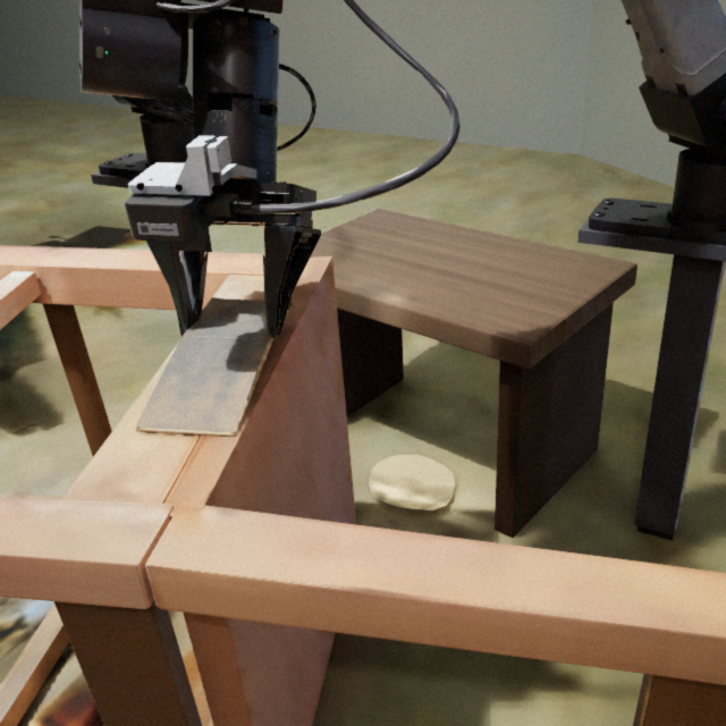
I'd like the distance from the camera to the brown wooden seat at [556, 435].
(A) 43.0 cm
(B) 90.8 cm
B
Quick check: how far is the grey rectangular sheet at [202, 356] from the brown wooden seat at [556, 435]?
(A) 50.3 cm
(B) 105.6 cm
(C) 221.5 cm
A
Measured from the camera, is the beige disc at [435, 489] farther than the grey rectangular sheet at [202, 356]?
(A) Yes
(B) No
A
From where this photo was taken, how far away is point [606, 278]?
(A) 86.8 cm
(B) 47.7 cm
A
